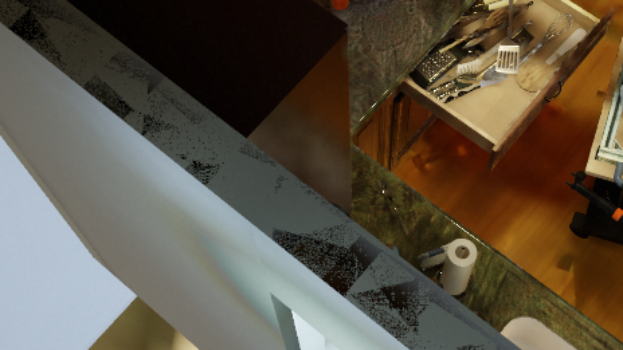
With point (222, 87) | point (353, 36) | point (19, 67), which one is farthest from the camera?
point (353, 36)

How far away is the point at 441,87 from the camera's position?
11.350ft

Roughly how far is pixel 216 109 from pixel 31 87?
1.445 ft

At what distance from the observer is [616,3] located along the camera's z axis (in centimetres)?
444.8

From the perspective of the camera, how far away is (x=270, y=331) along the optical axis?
2236 millimetres

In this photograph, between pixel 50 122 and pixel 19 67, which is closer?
pixel 19 67

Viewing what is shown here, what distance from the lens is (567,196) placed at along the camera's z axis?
4111mm

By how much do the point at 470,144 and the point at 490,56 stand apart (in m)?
0.76

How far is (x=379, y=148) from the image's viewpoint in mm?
3734

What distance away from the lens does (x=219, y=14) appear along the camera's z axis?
1828 millimetres

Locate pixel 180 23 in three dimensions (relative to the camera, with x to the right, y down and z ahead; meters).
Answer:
(-0.236, -0.274, 1.824)

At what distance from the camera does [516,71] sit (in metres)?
3.48

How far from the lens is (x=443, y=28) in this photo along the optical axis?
11.100 ft

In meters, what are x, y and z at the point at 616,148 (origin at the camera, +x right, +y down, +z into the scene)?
(1.000, -0.088, 3.376)

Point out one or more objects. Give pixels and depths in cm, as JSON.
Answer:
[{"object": "open wooden drawer", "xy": [485, 125], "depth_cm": 341.6}, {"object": "kitchen roll", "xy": [462, 251], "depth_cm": 275.6}, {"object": "grater", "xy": [439, 62], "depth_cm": 346.6}, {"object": "wooden paddle", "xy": [526, 78], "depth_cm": 346.9}]

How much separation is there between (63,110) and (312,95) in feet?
1.55

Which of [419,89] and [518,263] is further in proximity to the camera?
[518,263]

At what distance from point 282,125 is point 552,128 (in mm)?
2619
